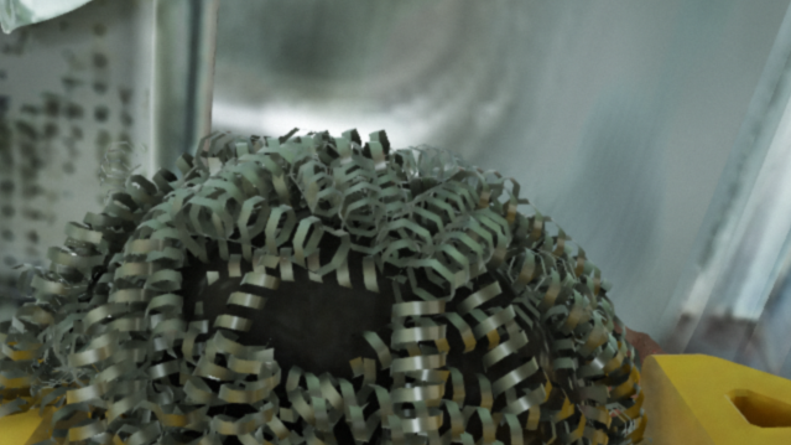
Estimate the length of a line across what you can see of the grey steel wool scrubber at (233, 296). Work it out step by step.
Actual size ≈ 4.7 cm
Opposite edges: (26, 296), (607, 296)
Size in the image = 607 - 26 = 581 px
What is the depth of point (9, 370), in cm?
8.6
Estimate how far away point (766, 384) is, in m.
0.085
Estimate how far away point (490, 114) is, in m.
0.375
